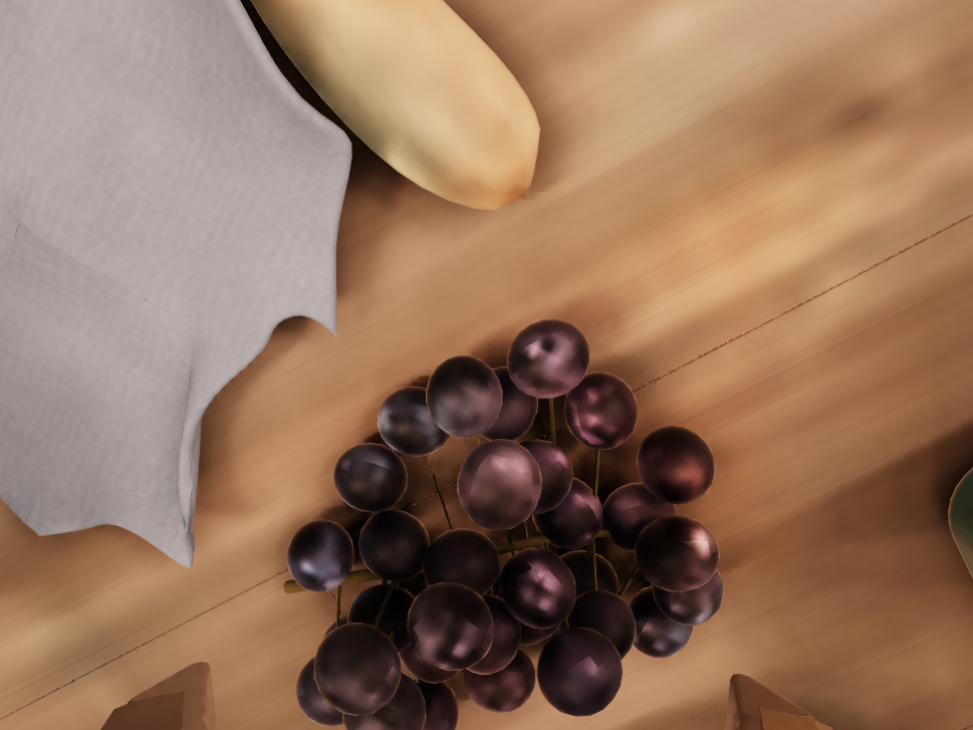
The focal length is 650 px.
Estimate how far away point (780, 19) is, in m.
0.158
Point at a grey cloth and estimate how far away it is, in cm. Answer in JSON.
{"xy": [131, 191], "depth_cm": 15.2}
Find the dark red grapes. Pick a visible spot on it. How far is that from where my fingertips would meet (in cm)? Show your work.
Where the fingertips would meet: pixel (470, 691), depth ≈ 13.9 cm
Dark red grapes: pixel (506, 489), depth ≈ 13.4 cm
Forward = object depth - fingertip depth = 13.4 - 13.9 = -0.5 cm
Right of the fingertips ≈ 0.7 cm
Down from the fingertips ≈ -4.4 cm
Straight-line distance = √(forward² + right² + down²) = √((-0.5)² + 0.7² + (-4.4)²) = 4.5 cm
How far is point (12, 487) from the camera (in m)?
0.182
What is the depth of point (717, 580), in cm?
17.0
